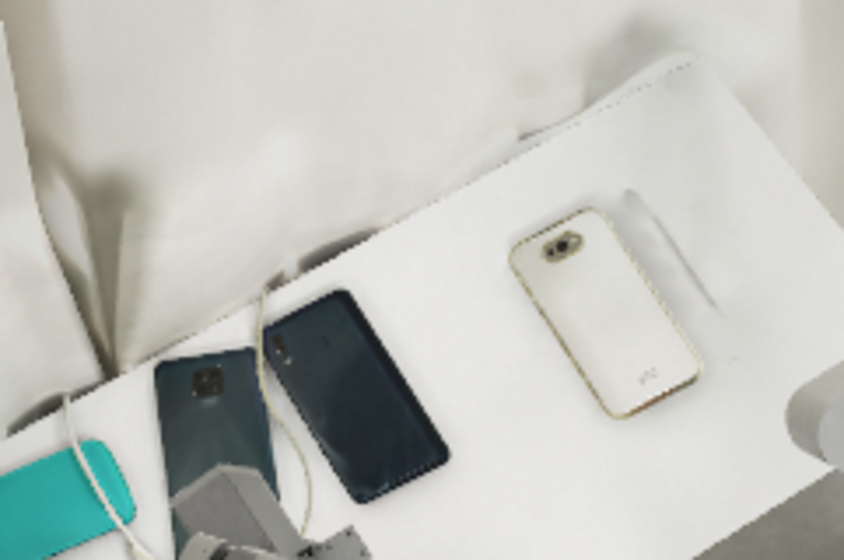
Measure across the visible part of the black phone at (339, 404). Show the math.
True size ~ 7.9 cm
Opposite edges: (305, 425), (398, 369)
Size in pixels = sqrt((398 - 305)**2 + (425 - 369)**2) = 109 px
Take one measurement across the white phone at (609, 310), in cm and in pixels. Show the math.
True size ~ 8.0 cm
Opposite edges: (560, 344), (650, 283)
Size in pixels = sqrt((650 - 560)**2 + (344 - 283)**2) = 109 px
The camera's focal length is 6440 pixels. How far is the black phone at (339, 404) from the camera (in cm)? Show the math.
Depth = focal length * true size / size in pixels = 6440 * 7.9 / 109 = 466.8 cm
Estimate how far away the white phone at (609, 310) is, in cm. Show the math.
Depth = focal length * true size / size in pixels = 6440 * 8.0 / 109 = 472.7 cm
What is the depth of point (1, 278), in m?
4.409
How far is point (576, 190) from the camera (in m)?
4.660
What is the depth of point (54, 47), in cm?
420.3
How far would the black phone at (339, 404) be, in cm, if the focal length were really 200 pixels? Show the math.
Depth = focal length * true size / size in pixels = 200 * 7.9 / 109 = 14.5 cm
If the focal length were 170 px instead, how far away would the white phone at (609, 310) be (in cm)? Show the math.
Depth = focal length * true size / size in pixels = 170 * 8.0 / 109 = 12.5 cm
